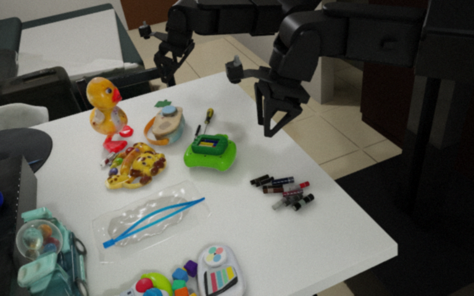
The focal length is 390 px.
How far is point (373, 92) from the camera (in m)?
2.182
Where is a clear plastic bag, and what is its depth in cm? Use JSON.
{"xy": [176, 207], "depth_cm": 70.8}
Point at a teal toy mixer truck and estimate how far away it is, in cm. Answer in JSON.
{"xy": [52, 245], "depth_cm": 66.1}
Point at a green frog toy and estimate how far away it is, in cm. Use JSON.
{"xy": [218, 159], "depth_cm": 87.7}
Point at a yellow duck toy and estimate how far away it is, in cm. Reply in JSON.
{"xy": [109, 96], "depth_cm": 97.1}
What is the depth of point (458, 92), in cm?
106.3
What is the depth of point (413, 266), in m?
1.258
